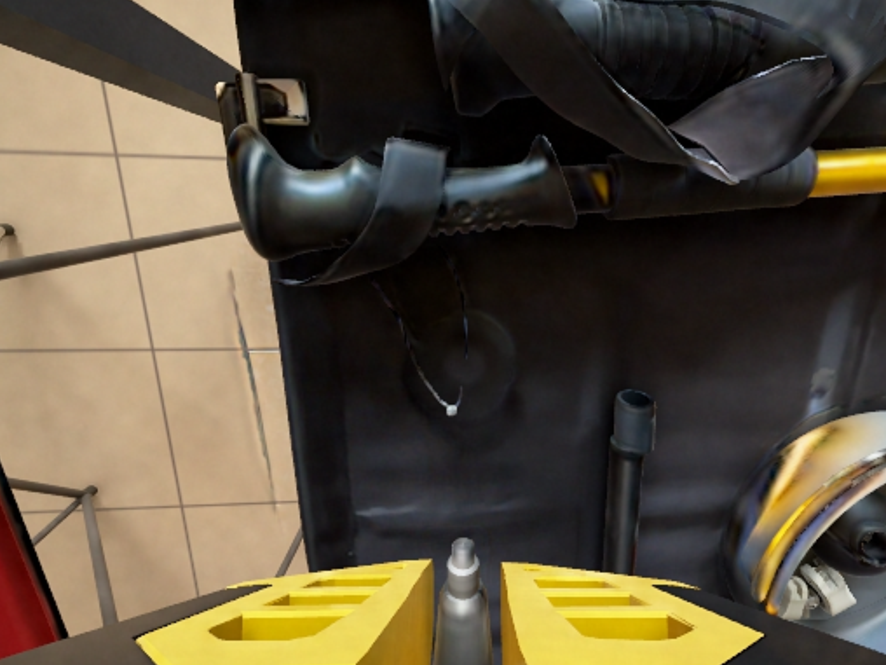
For alignment with the trekking pole located at (778, 89), the direction of travel is right.
For alignment with the yellow trekking pole located at (361, 196), the direction of travel is left.
In gripper coordinates, the vertical delta from the gripper's pointing axis to the trekking pole located at (778, 89) is 12.5 centimetres up.
From the lens, the yellow trekking pole located at (361, 196) is about 13.4 centimetres away.
The depth of the trekking pole located at (778, 89) is 12.0 centimetres.
